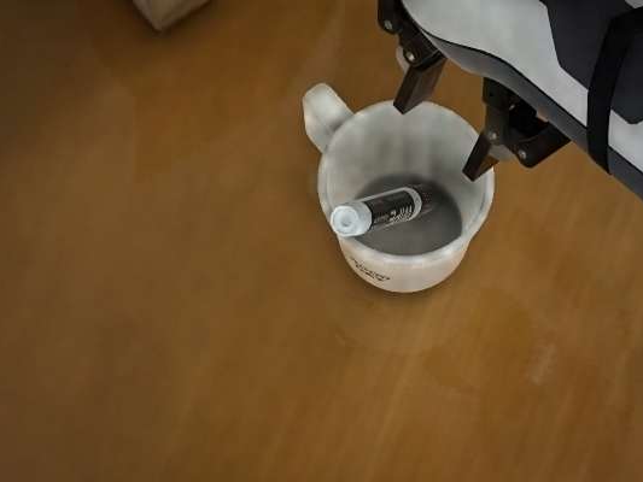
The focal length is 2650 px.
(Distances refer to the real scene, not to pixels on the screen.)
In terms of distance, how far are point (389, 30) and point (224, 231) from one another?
25.3 cm

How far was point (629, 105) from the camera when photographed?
939 mm

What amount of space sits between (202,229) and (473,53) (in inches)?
20.68

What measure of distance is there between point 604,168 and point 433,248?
1.799 ft

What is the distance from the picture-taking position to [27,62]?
61.39 inches

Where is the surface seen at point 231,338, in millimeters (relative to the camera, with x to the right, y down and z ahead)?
(-51, 55, 1505)

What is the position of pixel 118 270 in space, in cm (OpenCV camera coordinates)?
(-11.6, 1.7, 151.8)

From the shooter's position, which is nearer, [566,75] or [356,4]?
[566,75]

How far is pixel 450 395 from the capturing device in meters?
1.492

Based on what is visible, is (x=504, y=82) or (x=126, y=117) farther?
(x=126, y=117)

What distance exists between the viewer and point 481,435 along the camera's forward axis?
4.871 ft

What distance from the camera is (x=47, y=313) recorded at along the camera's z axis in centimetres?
151.1

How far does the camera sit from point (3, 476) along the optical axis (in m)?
1.482

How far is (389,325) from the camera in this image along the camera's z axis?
150.5cm

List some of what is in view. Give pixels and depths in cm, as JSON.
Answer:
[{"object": "marker", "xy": [342, 219], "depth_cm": 141.0}]

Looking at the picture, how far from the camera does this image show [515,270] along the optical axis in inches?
59.63

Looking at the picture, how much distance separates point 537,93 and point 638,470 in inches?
20.86
